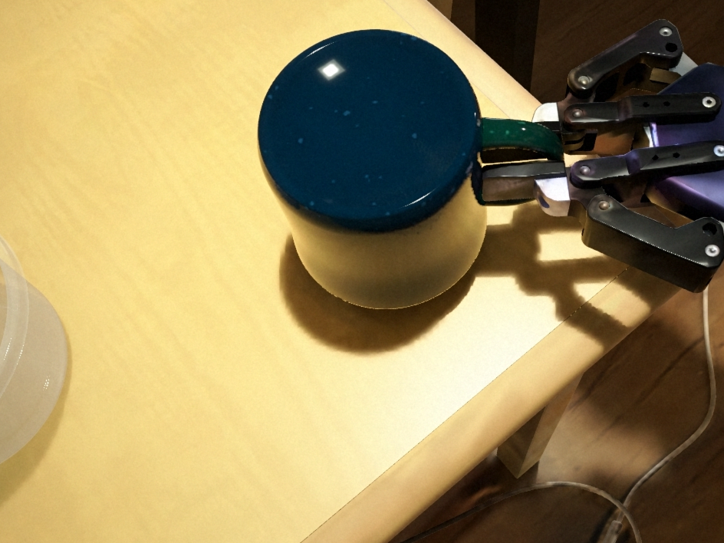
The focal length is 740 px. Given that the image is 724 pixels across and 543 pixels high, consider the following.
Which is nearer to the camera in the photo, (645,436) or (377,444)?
(377,444)

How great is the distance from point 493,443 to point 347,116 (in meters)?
0.181

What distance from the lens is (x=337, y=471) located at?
1.230 ft

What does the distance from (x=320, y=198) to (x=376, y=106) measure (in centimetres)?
4.8

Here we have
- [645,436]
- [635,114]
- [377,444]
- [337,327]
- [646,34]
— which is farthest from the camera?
[645,436]

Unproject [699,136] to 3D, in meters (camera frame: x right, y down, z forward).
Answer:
(0.150, -0.060, 0.320)

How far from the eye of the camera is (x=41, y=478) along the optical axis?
0.396 metres

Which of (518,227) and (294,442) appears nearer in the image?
(294,442)

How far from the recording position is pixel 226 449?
1.272 feet

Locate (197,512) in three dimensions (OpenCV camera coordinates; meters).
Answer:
(-0.082, 0.121, 0.377)

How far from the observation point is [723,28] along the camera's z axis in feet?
4.450

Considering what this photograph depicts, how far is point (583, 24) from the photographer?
4.606 feet

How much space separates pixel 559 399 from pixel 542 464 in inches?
18.14

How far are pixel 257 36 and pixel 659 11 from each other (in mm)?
1158

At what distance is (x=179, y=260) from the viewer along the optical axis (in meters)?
0.435

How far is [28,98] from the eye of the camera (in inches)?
19.56

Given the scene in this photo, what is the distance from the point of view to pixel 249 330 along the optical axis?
411 mm

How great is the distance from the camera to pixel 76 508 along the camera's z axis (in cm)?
38.7

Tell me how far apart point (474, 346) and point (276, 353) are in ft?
0.350

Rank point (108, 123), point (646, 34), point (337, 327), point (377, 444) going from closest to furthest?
1. point (646, 34)
2. point (377, 444)
3. point (337, 327)
4. point (108, 123)

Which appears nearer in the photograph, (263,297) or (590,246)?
(590,246)

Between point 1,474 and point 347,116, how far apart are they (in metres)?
0.265

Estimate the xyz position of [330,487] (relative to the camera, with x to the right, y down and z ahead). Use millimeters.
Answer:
(-16, 108, 372)
